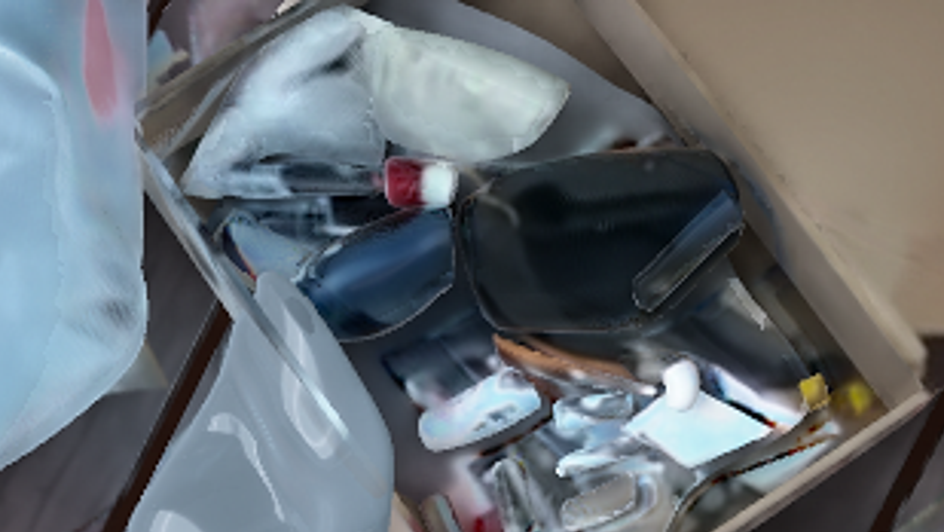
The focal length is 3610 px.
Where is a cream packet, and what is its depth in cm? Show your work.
Pixel: (502, 96)
Edges: (373, 78), (549, 123)
Span in pixels = sqrt((549 - 373)^2 + (123 - 78)^2) = 182 px
Actual span: about 5.7 cm
Distance = focal length * actual span / span in pixels = 3610 * 5.7 / 182 = 113.1 cm
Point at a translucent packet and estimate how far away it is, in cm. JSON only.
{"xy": [285, 111], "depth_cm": 109.5}
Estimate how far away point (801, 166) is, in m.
1.091
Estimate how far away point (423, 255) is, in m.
1.085
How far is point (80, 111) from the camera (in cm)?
102.6
